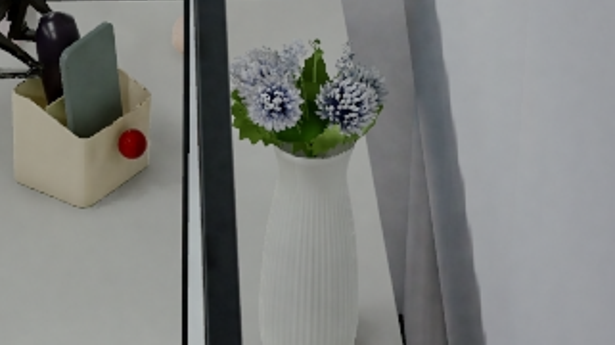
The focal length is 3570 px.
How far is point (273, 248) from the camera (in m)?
3.37
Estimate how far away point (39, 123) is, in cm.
366.4
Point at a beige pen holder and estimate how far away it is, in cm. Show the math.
Location: (87, 183)
Edges: (13, 140), (149, 136)
Apparent size = √((149 - 13)² + (140 - 136)²) = 136 px
Physical size ≈ 14.1 cm
Depth = focal length · physical size / apparent size = 3570 · 14.1 / 136 = 370.1 cm
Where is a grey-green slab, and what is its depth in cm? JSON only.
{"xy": [87, 58], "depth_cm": 363.3}
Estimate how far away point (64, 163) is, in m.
3.67
